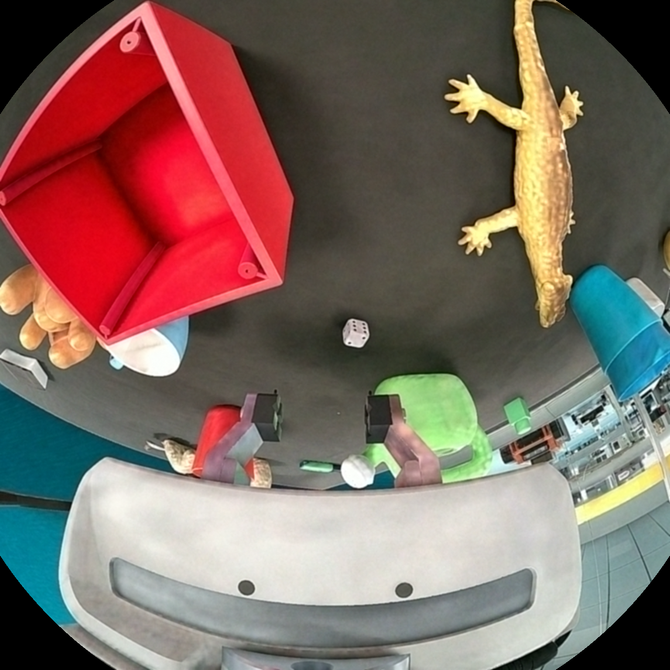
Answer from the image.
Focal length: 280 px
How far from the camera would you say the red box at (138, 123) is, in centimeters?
about 8.9 centimeters

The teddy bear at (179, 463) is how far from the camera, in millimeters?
about 396 millimeters

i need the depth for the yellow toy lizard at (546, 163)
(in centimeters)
about 9.4 centimeters

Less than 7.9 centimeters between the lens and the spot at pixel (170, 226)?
nope

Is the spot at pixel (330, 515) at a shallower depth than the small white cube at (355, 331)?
yep

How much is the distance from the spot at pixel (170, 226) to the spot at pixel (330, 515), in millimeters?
about 172 millimeters

